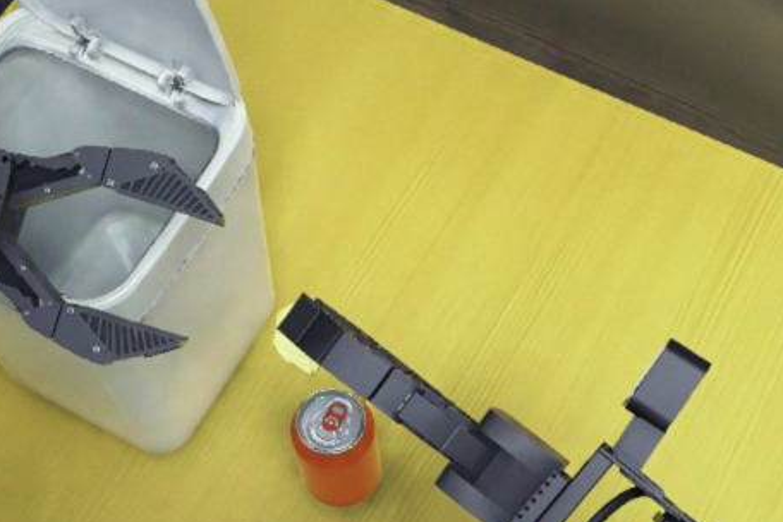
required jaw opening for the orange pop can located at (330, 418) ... 64 millimetres
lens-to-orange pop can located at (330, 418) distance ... 1192 millimetres
